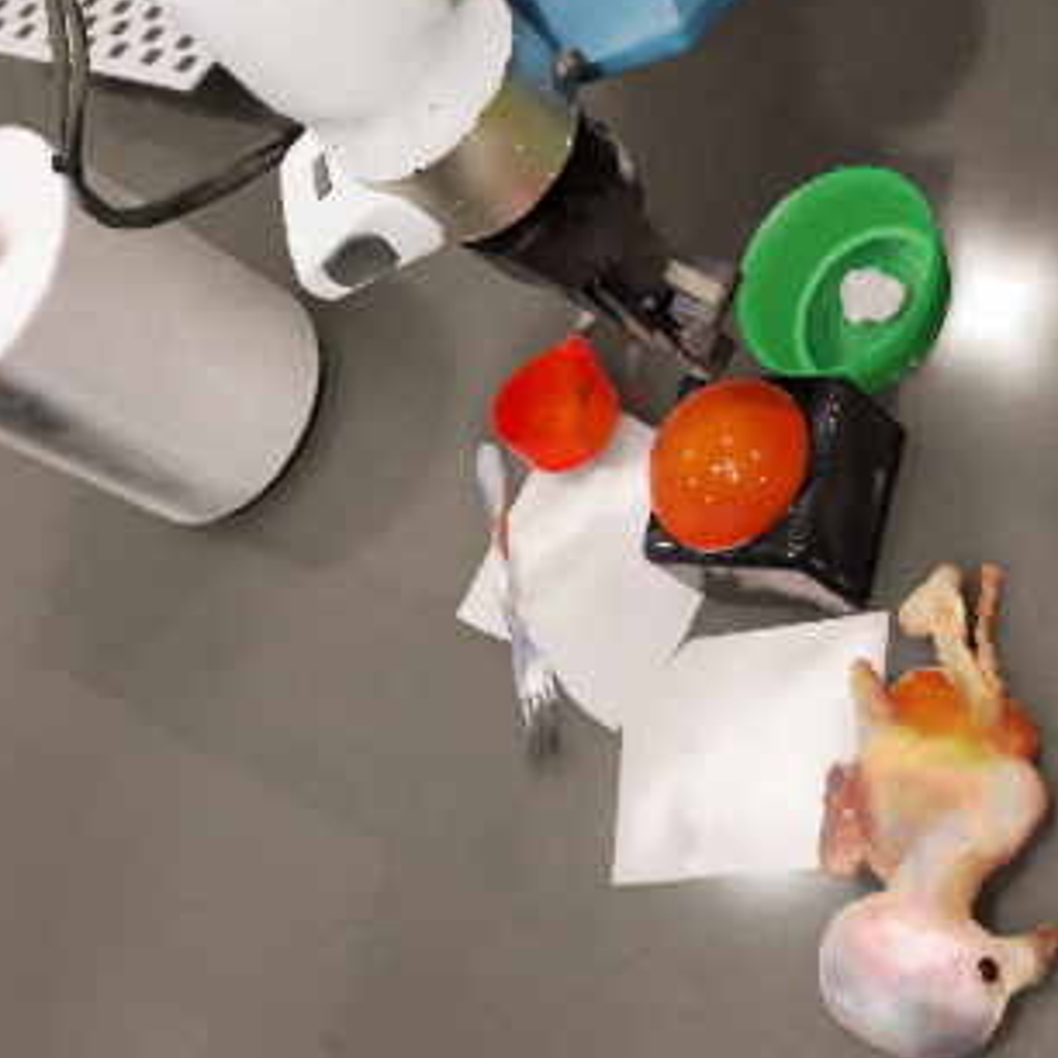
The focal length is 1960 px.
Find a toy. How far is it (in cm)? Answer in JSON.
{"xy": [921, 949], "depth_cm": 88.8}
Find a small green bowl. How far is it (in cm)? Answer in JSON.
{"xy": [890, 229], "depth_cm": 107.0}
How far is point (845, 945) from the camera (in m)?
0.900
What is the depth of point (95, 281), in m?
1.120
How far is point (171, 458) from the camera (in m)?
1.218
